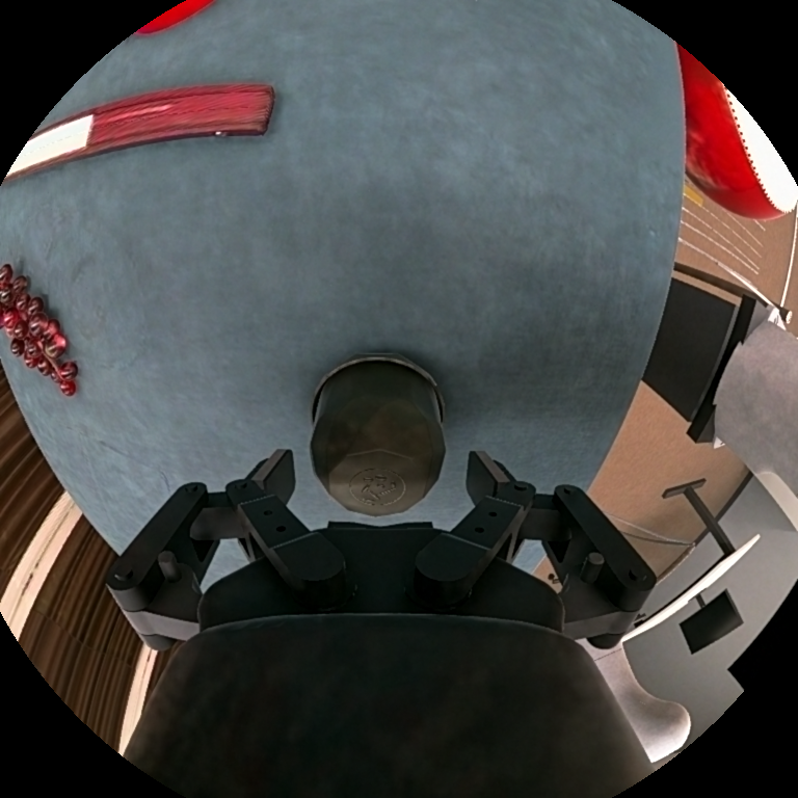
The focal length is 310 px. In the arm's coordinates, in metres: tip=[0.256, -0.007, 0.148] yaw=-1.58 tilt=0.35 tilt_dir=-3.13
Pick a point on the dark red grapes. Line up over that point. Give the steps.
Dark red grapes: at (64, 373)
Spot straight below the gripper: (380, 404)
Error right in the image ≈ -0.278 m
Error up in the image ≈ 0.033 m
Image right, in the arm's axes = (cos(yaw), sin(yaw)) = (cos(-1.58), sin(-1.58)) = (-0.009, -1.000)
Image up, in the arm's axes = (-sin(yaw), cos(yaw)) = (1.000, -0.009)
Move = error right × image right + error up × image up = -0.278 × (-0.009, -1.000) + 0.033 × (1.000, -0.009) = (0.036, 0.278) m
Goal = tip + move = (0.256, -0.007) + (0.036, 0.278) = (0.292, 0.271) m
Distance to move = √(0.036² + 0.278²) = 0.280 m
Lined up before moving (within 0.02 m)? 0.280 ≥ 0.02, so no
